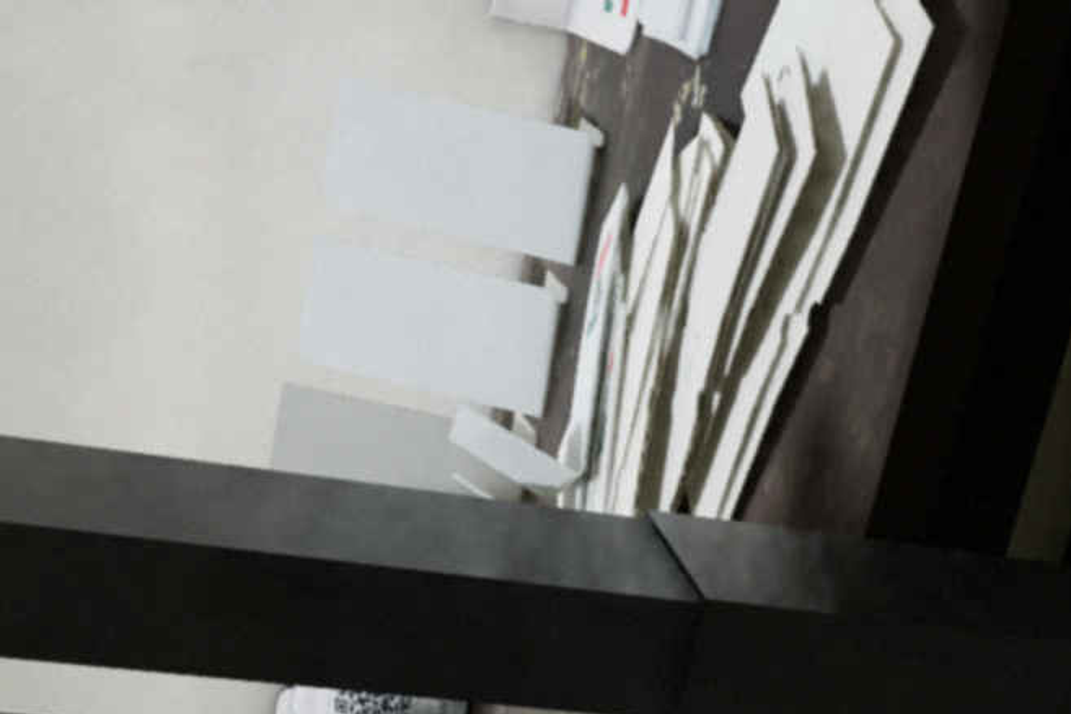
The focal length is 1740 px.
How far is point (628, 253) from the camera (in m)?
1.15
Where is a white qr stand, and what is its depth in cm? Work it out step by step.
Location: (419, 310)
Opposite edges: (305, 304), (559, 346)
Apparent span = √((559 − 305)² + (346 − 304)²) = 257 px
Physical span ≈ 20.4 cm
Depth = focal length × physical span ÷ apparent span = 1740 × 20.4 ÷ 257 = 138.1 cm
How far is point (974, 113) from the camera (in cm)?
73.2
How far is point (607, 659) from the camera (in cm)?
52.8
